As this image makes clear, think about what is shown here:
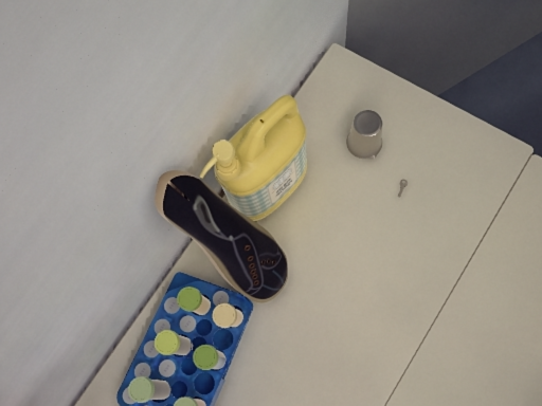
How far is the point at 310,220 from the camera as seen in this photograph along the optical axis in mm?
1011

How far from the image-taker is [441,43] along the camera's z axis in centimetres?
152.7

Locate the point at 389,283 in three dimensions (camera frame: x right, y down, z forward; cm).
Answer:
(18.6, 12.7, 97.1)

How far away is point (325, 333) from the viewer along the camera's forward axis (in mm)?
956

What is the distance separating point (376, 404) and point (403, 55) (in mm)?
854

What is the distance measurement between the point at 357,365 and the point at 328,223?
0.227 metres

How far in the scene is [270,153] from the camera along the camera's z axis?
85.4 centimetres

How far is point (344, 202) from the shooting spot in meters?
1.015

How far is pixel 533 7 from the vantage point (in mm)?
1676

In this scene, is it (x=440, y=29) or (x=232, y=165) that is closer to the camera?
(x=232, y=165)

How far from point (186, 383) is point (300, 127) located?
1.335 ft

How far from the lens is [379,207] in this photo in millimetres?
1008

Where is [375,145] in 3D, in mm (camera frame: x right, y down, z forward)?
(169, -93, 999)

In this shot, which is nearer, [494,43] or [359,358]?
[359,358]

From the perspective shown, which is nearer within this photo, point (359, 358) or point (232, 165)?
point (232, 165)

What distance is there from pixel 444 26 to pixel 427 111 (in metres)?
0.488

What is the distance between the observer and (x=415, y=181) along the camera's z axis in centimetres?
101.7
